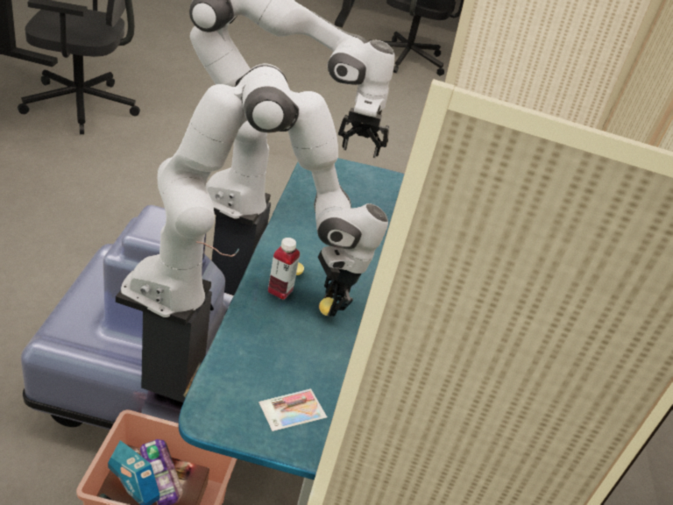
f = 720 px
Q: Give me the range from the camera to the spot at (x=153, y=374). Use metres.
A: I'd say 2.08 m.
Q: Please determine whether the rectangular picture card at (x=291, y=403) is closer to the camera than the spot at (x=645, y=3).
A: yes
Q: I'm wondering how far the spot at (x=644, y=156) is from the red bottle at (x=284, y=283). Use metres.
A: ~1.21 m
